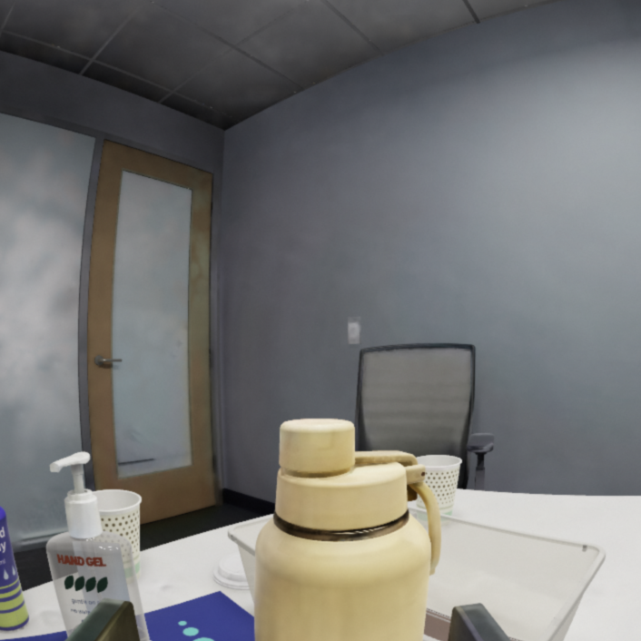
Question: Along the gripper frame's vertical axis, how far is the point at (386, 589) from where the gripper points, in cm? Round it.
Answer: Down 3 cm.

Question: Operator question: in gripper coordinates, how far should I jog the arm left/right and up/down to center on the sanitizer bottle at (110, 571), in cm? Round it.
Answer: Left 15 cm and down 9 cm.

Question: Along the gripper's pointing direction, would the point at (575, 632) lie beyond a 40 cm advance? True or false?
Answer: False.

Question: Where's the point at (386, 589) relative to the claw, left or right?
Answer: Right.

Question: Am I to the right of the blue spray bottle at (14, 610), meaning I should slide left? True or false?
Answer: True.

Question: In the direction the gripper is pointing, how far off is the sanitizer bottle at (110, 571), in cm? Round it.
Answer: 19 cm.

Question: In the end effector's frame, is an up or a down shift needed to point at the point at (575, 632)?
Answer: Down.

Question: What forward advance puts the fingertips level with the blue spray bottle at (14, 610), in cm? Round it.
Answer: 24 cm.

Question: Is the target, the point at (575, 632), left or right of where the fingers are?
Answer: Right.

